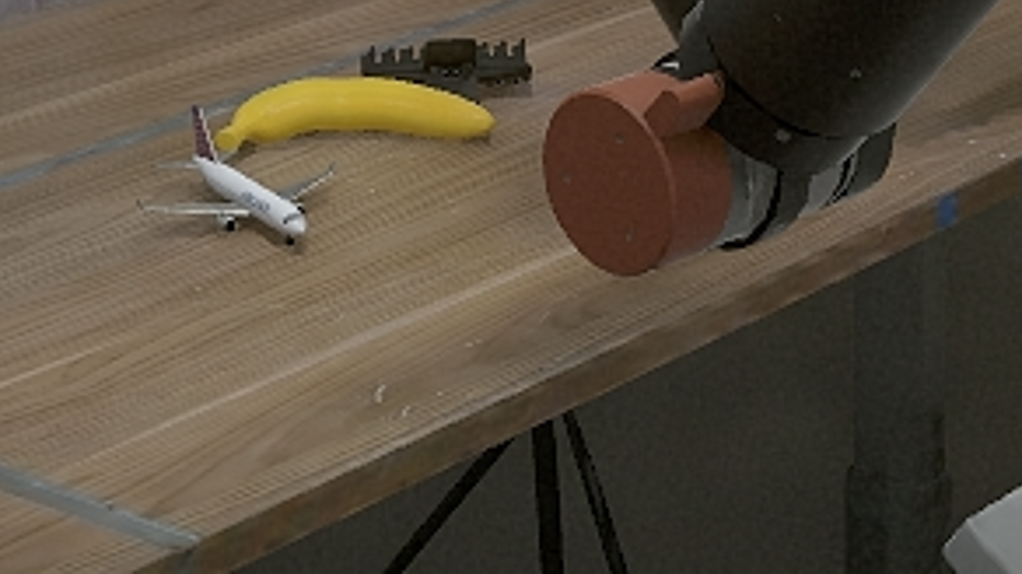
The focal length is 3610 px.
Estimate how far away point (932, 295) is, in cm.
290.9
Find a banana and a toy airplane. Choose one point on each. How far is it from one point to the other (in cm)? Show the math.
Banana: at (330, 99), depth ≈ 226.0 cm
Toy airplane: at (285, 208), depth ≈ 206.1 cm
Offset across the image ≈ 5.8 cm
Depth offset = 226.0 - 206.1 = 19.9 cm
Total distance = sqrt(offset across the image^2 + depth offset^2) = sqrt(5.8^2 + 19.9^2) = 20.7 cm
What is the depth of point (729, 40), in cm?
158.5
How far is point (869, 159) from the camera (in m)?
1.694
